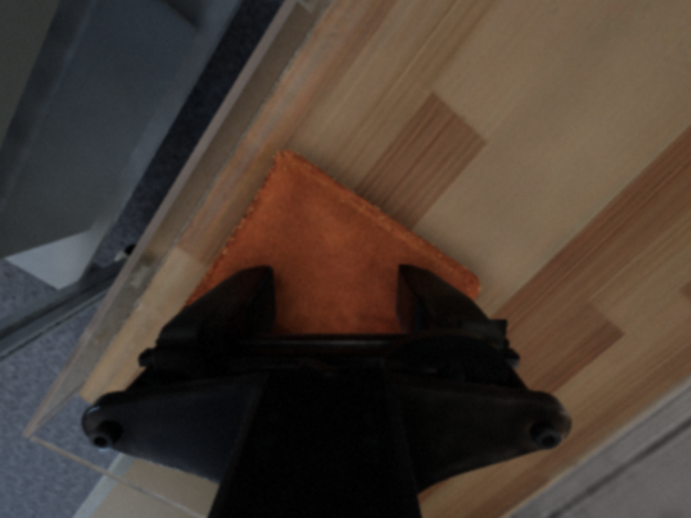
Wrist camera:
the point at 86,165 depth value = 36.6 cm
lens-to-point at 494,355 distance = 7.0 cm
closer to camera (the point at 415,463 vs the point at 94,129) = the point at 415,463
the point at 338,336 or the point at 25,292 in front = the point at 338,336
depth of the point at 31,448 = 90.1 cm
range the point at 25,292 to the point at 415,463 = 102.4 cm
